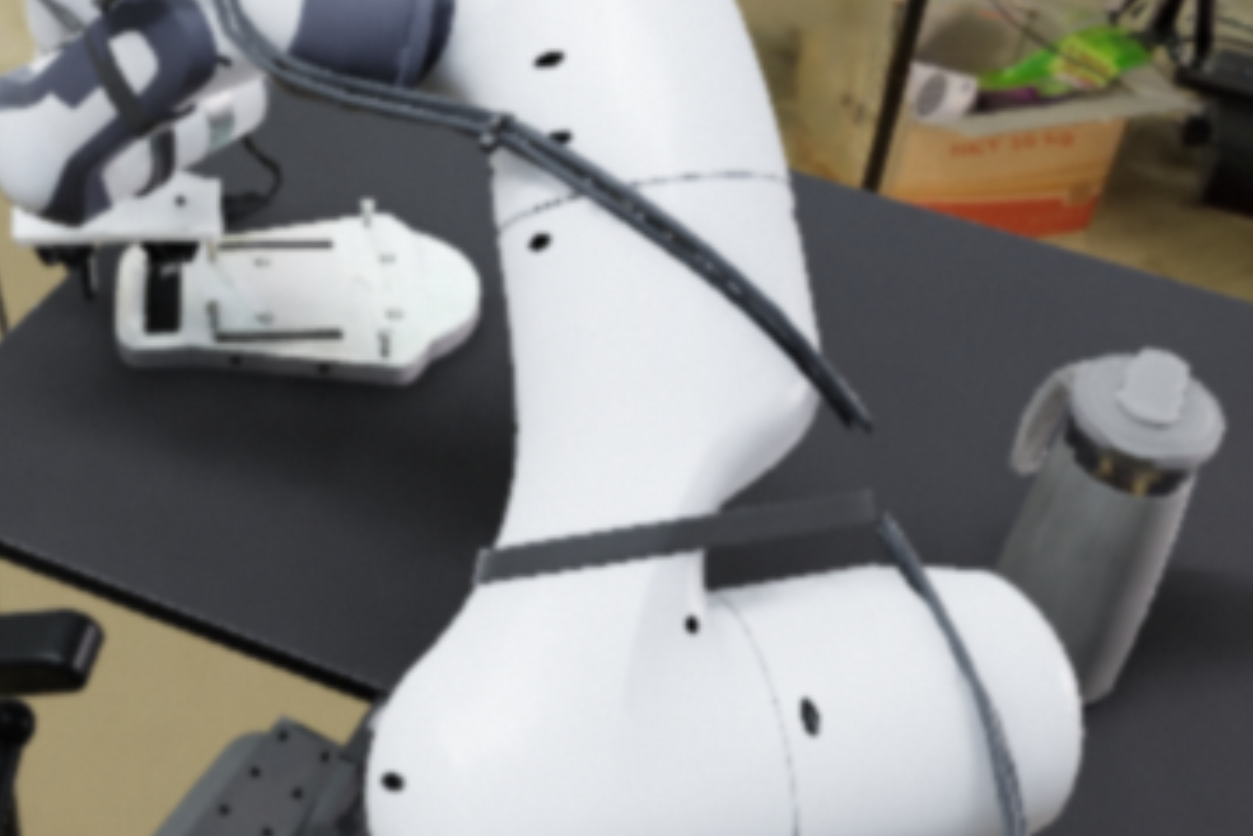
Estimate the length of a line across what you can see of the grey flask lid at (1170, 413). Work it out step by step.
Real size ~ 8.5 cm
Opposite edges: (1078, 376), (1221, 434)
Size in the image = sqrt((1221 - 1078)**2 + (434 - 376)**2) = 154 px
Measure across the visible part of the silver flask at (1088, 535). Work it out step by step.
Real size ~ 8.8 cm
Opposite edges: (1022, 514), (1164, 561)
Size in the image = sqrt((1164 - 1022)**2 + (561 - 514)**2) = 150 px
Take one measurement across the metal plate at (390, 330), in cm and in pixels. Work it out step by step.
Real size ~ 28.1 cm
Opposite edges: (119, 273), (478, 299)
Size in the image = sqrt((478 - 119)**2 + (299 - 273)**2) = 360 px
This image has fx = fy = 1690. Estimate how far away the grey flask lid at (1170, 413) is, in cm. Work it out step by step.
Depth = focal length * real size / size in the image = 1690 * 8.5 / 154 = 93.3 cm
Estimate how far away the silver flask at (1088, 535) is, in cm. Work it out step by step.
Depth = focal length * real size / size in the image = 1690 * 8.8 / 150 = 99.1 cm
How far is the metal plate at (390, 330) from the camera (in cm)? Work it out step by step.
Depth = focal length * real size / size in the image = 1690 * 28.1 / 360 = 131.9 cm
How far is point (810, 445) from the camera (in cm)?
127.3
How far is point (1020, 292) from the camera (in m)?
1.449
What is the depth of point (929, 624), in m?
0.578
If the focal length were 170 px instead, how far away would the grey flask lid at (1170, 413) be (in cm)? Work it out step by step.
Depth = focal length * real size / size in the image = 170 * 8.5 / 154 = 9.4 cm
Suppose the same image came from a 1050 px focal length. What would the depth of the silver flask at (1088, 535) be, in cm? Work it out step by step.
Depth = focal length * real size / size in the image = 1050 * 8.8 / 150 = 61.6 cm
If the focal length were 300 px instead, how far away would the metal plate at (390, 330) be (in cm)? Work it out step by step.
Depth = focal length * real size / size in the image = 300 * 28.1 / 360 = 23.4 cm
